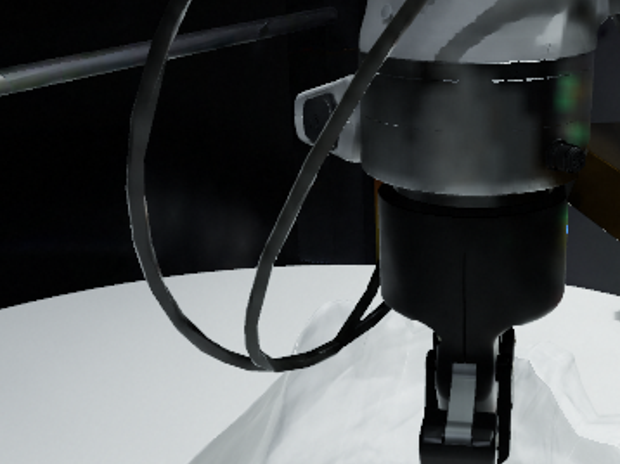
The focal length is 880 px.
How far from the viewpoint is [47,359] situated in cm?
76.3

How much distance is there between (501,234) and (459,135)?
4.2 cm

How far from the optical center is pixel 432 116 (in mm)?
295

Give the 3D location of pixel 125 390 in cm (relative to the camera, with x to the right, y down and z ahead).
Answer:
(-14.2, 12.3, 70.5)

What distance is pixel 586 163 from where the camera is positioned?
1.014ft

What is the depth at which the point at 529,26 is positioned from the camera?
11.15 inches

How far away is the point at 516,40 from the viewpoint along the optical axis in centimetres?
28.3

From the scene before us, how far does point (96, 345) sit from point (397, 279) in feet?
1.645

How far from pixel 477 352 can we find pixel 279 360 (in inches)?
3.50

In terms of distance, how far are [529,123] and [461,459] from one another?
0.391 ft

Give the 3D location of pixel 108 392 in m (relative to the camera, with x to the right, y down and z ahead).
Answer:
(-0.155, 0.124, 0.705)

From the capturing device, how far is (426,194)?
0.320 m

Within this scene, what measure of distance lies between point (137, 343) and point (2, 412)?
5.12 inches

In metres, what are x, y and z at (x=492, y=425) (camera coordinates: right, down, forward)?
(0.065, 0.069, 0.310)

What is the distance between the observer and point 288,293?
864mm

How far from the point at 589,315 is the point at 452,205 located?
514 millimetres

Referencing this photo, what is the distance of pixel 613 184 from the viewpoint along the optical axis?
0.297 m

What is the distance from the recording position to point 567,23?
28.9 centimetres
